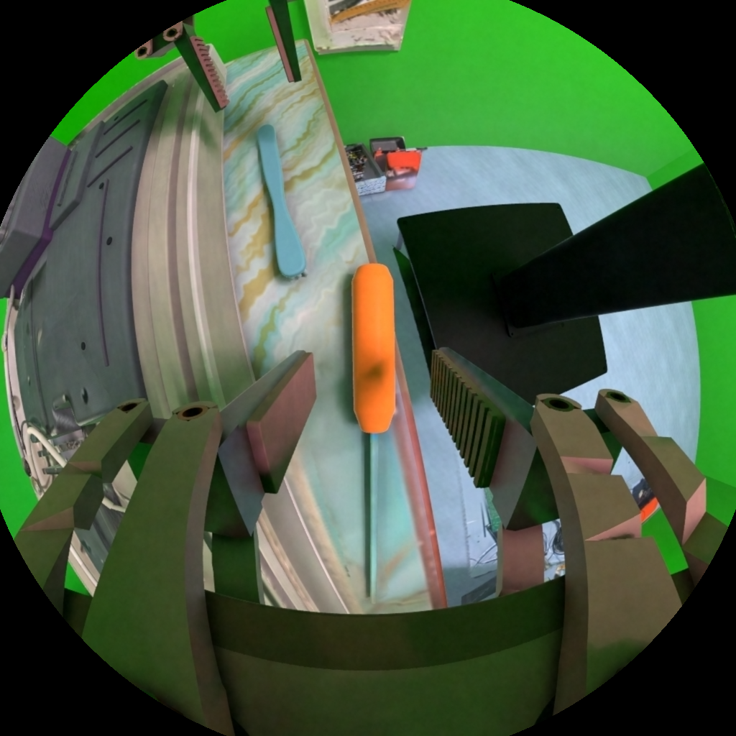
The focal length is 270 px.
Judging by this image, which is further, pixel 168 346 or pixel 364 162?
pixel 364 162

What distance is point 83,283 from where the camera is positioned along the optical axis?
11.1cm

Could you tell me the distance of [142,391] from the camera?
12.1 centimetres

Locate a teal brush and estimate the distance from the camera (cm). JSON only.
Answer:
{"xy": [290, 251], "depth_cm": 14.0}

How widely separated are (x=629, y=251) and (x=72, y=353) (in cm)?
59.2

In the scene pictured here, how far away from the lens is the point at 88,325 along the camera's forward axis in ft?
0.373

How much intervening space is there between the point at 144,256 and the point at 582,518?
204mm

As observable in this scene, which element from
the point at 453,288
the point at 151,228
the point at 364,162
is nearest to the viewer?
the point at 151,228

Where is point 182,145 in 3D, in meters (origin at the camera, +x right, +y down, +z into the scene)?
(-0.130, -0.156, 0.112)

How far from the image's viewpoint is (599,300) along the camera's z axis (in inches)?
12.07

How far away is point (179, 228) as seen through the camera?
11.5cm

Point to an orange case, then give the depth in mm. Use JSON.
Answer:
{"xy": [395, 176], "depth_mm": 821}

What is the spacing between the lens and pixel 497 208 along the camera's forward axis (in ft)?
2.008

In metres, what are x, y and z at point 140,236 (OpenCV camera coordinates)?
(-0.146, -0.084, 0.117)

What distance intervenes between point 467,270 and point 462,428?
25.67 inches

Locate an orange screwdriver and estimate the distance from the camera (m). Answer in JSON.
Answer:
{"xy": [366, 361], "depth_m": 0.139}

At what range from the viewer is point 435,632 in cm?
1.3

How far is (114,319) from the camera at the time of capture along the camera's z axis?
11.3cm

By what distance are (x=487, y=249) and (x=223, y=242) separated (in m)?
0.666

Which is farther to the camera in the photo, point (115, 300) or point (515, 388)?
point (515, 388)
